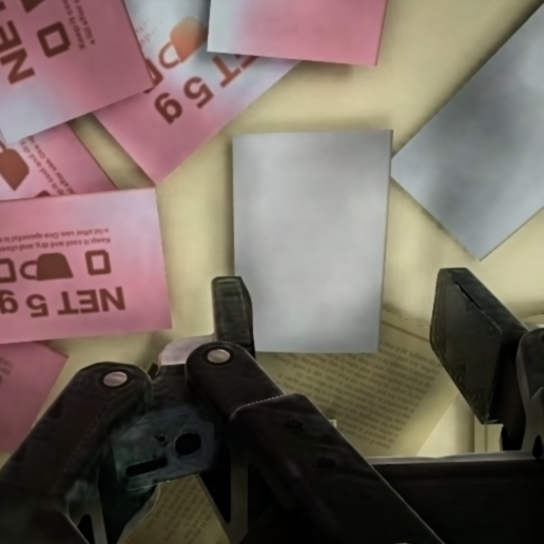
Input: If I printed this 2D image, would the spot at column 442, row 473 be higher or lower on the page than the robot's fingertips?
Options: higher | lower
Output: lower
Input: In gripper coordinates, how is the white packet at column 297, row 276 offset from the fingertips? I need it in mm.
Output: 9 millimetres left, 3 millimetres up, 9 millimetres forward
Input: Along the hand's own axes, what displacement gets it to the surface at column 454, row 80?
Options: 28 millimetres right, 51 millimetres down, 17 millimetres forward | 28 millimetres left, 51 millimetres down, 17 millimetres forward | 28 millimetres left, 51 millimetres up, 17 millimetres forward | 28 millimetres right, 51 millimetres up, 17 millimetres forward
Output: 28 millimetres right, 51 millimetres up, 17 millimetres forward
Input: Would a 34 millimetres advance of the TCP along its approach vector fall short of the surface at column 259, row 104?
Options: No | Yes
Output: No
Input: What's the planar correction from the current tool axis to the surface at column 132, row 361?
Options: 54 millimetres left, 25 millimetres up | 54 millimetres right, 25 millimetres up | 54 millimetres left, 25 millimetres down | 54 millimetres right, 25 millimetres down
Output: 54 millimetres left, 25 millimetres down
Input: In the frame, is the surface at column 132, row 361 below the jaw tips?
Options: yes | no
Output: yes
